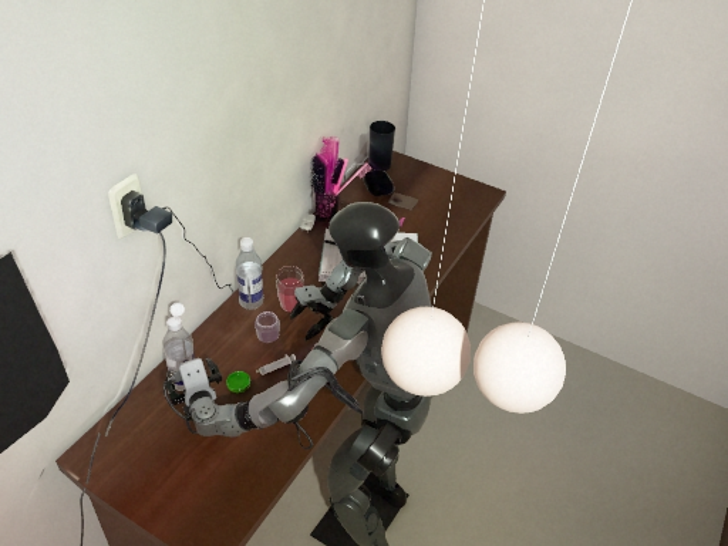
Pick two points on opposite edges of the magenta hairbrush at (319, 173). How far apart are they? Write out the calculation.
Real size ≈ 12.7 cm
Opposite edges: (319, 153), (319, 194)
Size in pixels = 194 - 153 = 41 px
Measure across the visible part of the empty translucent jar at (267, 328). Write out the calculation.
Real size ≈ 8.0 cm
Opposite edges: (267, 311), (267, 342)
Size in pixels = 342 - 311 = 31 px
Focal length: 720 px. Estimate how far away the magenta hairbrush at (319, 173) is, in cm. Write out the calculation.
Depth = focal length * real size / size in pixels = 720 * 12.7 / 41 = 223.0 cm
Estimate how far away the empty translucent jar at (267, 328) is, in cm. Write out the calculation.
Depth = focal length * real size / size in pixels = 720 * 8.0 / 31 = 185.8 cm
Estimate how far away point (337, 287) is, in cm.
181.3
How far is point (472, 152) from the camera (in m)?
2.63
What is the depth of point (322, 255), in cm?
207.9
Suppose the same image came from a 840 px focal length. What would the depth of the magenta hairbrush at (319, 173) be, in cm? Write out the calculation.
Depth = focal length * real size / size in pixels = 840 * 12.7 / 41 = 260.2 cm
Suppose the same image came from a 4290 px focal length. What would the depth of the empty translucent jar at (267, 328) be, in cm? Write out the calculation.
Depth = focal length * real size / size in pixels = 4290 * 8.0 / 31 = 1107.1 cm
